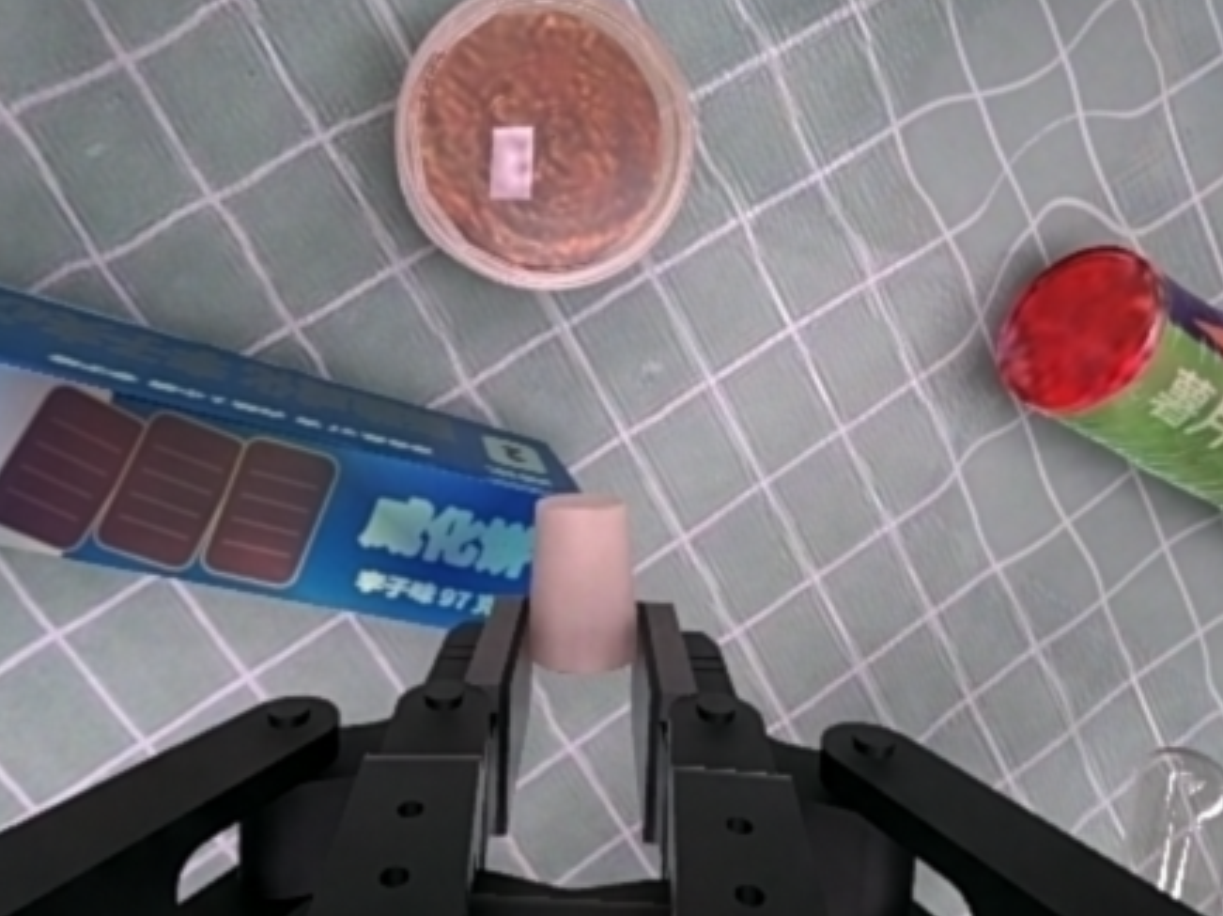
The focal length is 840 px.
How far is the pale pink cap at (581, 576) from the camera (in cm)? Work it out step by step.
Physical size: about 2.9 cm
Opposite edges: (581, 493), (581, 672)
Apparent size = 672 - 493 = 179 px
Distance from the camera = focal length * physical size / apparent size = 840 * 2.9 / 179 = 13.6 cm
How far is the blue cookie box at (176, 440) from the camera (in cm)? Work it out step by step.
Physical size: about 7.2 cm
Opposite edges: (151, 574), (195, 341)
Apparent size = sqrt((195 - 151)^2 + (574 - 341)^2) = 237 px
Distance from the camera = focal length * physical size / apparent size = 840 * 7.2 / 237 = 25.5 cm
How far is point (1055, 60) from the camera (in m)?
0.338
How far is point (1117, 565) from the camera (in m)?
0.381
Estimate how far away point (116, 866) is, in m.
0.079
